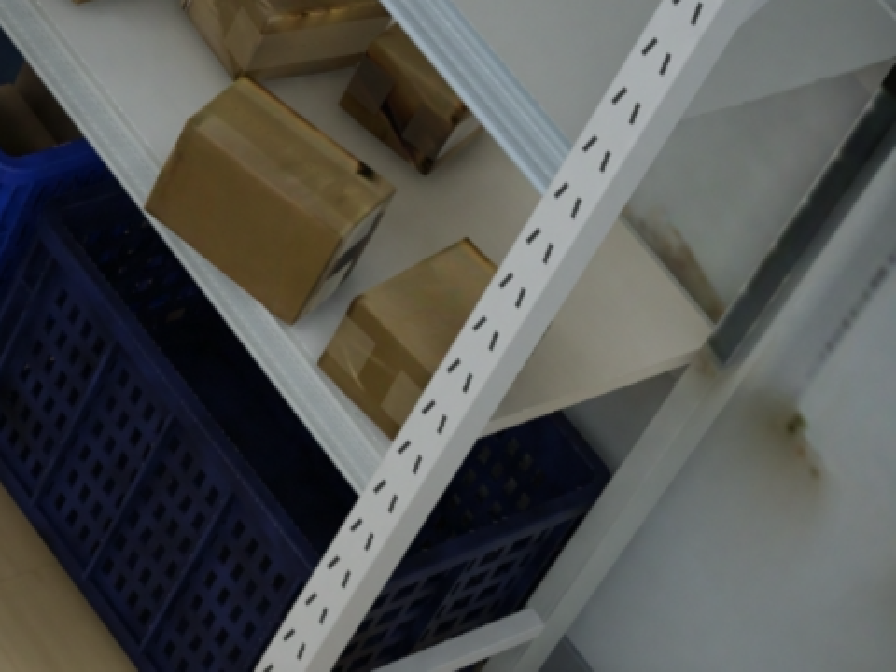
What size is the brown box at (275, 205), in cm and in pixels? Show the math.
True size ≈ 18.3 cm
Opposite edges: (181, 134), (354, 265)
Apparent size = √((354 − 181)² + (265 − 134)²) = 217 px
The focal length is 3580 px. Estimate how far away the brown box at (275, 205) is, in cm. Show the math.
Depth = focal length × true size ÷ apparent size = 3580 × 18.3 ÷ 217 = 301.9 cm
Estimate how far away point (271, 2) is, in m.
3.035
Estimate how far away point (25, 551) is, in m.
3.314
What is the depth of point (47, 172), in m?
3.189
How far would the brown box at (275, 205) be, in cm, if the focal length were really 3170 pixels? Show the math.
Depth = focal length × true size ÷ apparent size = 3170 × 18.3 ÷ 217 = 267.3 cm
